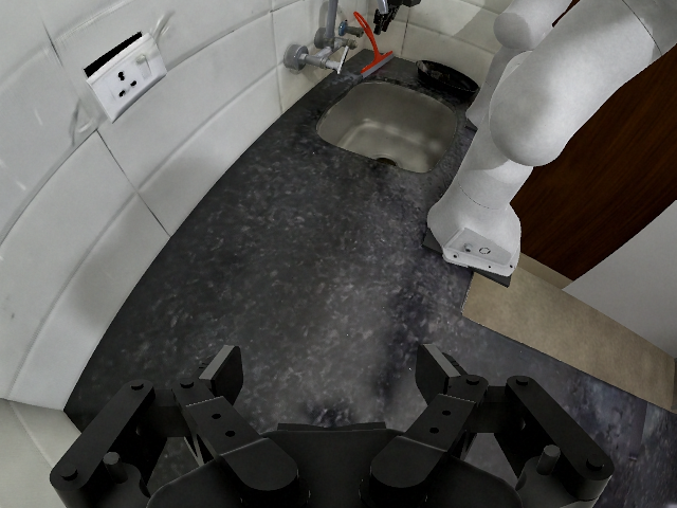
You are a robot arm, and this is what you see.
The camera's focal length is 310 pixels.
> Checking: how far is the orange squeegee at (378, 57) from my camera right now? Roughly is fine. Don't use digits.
Ninety-two centimetres
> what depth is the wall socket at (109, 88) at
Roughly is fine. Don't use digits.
Thirty centimetres
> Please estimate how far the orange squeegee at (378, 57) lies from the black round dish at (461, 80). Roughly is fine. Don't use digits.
Thirty-one centimetres
